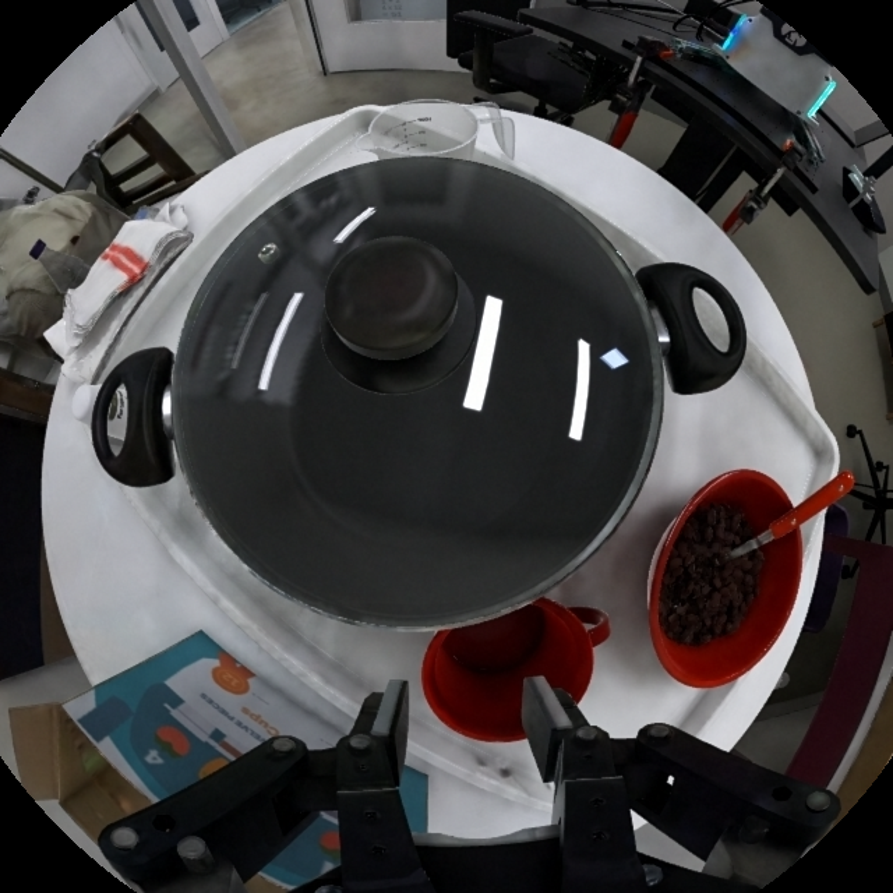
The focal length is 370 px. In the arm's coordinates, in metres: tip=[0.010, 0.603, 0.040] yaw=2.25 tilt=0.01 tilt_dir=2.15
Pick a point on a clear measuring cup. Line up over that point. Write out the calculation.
Clear measuring cup: at (427, 137)
Spot straight below the gripper: (455, 602)
Error right in the picture ≈ -0.023 m
Error up in the picture ≈ 0.377 m
Picture right, in the arm's axes = (cos(yaw), sin(yaw)) = (cos(2.25), sin(2.25)) = (-0.628, 0.778)
Picture up, in the arm's axes = (-sin(yaw), cos(yaw)) = (-0.778, -0.628)
Move = error right · picture right + error up · picture up = -0.023 · (-0.628, 0.778) + 0.377 · (-0.778, -0.628) = (-0.279, -0.255) m
Goal = tip + move = (0.010, 0.603) + (-0.279, -0.255) = (-0.269, 0.348) m
Length of the move = √((-0.279)² + (-0.255)²) = 0.378 m
Lined up already (within 0.02 m)? 0.378 ≥ 0.02, so no
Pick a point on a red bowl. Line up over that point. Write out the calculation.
Red bowl: at (758, 511)
Spot straight below the gripper: (455, 602)
Error right in the picture ≈ 0.246 m
Error up in the picture ≈ 0.053 m
Picture right, in the arm's axes = (cos(yaw), sin(yaw)) = (cos(2.25), sin(2.25)) = (-0.628, 0.778)
Picture up, in the arm's axes = (-sin(yaw), cos(yaw)) = (-0.778, -0.628)
Move = error right · picture right + error up · picture up = 0.246 · (-0.628, 0.778) + 0.053 · (-0.778, -0.628) = (-0.196, 0.158) m
Goal = tip + move = (0.010, 0.603) + (-0.196, 0.158) = (-0.186, 0.761) m
Length of the move = √((-0.196)² + 0.158²) = 0.252 m
Lined up already (within 0.02 m)? 0.252 ≥ 0.02, so no
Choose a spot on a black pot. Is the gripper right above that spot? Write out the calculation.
Black pot: at (664, 293)
Spot straight below the gripper: (455, 602)
Error right in the picture ≈ 0.112 m
Error up in the picture ≈ 0.181 m
Picture right, in the arm's axes = (cos(yaw), sin(yaw)) = (cos(2.25), sin(2.25)) = (-0.628, 0.778)
Picture up, in the arm's axes = (-sin(yaw), cos(yaw)) = (-0.778, -0.628)
Move = error right · picture right + error up · picture up = 0.112 · (-0.628, 0.778) + 0.181 · (-0.778, -0.628) = (-0.211, -0.027) m
Goal = tip + move = (0.010, 0.603) + (-0.211, -0.027) = (-0.201, 0.576) m
Length of the move = √((-0.211)² + (-0.027)²) = 0.213 m
Lined up (within 0.02 m)? 0.213 ≥ 0.02, so no
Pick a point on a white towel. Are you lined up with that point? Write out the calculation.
White towel: at (127, 272)
Spot straight below the gripper: (455, 602)
Error right in the picture ≈ -0.308 m
Error up in the picture ≈ 0.269 m
Picture right, in the arm's axes = (cos(yaw), sin(yaw)) = (cos(2.25), sin(2.25)) = (-0.628, 0.778)
Picture up, in the arm's axes = (-sin(yaw), cos(yaw)) = (-0.778, -0.628)
Move = error right · picture right + error up · picture up = -0.308 · (-0.628, 0.778) + 0.269 · (-0.778, -0.628) = (-0.016, -0.409) m
Goal = tip + move = (0.010, 0.603) + (-0.016, -0.409) = (-0.006, 0.194) m
Length of the move = √((-0.016)² + (-0.409)²) = 0.409 m
Lined up (within 0.02 m)? 0.409 ≥ 0.02, so no
